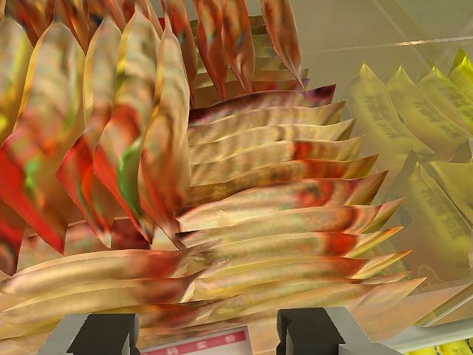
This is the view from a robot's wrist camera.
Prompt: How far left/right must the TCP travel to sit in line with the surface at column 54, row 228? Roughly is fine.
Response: left by 8 centimeters

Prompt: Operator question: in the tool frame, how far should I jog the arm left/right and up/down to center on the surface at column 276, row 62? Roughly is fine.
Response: right by 6 centimeters, then up by 9 centimeters

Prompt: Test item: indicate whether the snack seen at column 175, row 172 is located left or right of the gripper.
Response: left

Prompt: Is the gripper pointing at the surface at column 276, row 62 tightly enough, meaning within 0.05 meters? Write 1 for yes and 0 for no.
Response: 0

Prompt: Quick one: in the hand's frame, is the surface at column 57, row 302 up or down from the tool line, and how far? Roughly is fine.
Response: down by 3 centimeters

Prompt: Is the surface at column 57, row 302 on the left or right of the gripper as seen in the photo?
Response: left

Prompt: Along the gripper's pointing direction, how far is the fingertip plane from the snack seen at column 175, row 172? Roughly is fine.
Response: 13 centimeters

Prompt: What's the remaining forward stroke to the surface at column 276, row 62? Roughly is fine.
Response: 26 centimeters

